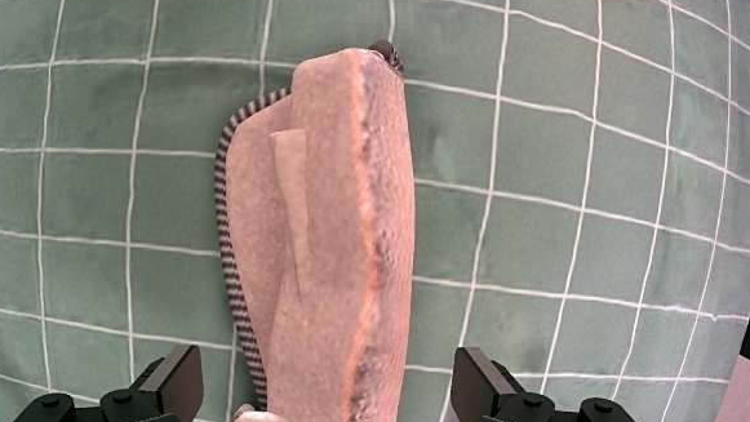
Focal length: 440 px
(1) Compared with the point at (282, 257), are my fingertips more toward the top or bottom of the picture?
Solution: bottom
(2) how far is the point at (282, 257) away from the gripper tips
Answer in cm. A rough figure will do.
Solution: 4 cm
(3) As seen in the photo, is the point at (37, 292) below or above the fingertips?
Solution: above
